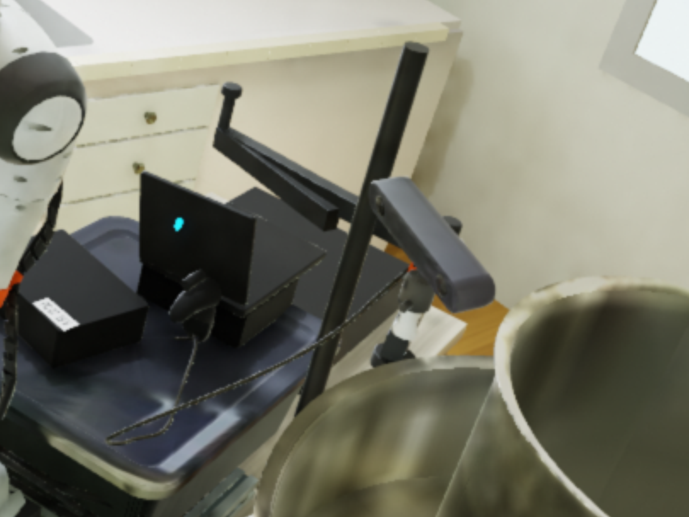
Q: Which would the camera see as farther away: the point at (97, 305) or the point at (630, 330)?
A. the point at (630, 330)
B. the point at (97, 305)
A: B
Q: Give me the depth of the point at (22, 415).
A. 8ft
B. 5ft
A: B
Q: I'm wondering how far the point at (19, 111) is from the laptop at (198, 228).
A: 2ft
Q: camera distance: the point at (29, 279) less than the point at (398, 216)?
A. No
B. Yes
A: A
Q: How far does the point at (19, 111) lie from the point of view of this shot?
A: 3ft
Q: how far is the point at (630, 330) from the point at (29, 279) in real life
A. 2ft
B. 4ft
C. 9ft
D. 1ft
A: B
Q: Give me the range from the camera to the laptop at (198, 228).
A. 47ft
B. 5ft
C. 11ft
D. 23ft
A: B
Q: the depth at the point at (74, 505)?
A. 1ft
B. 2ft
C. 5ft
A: C
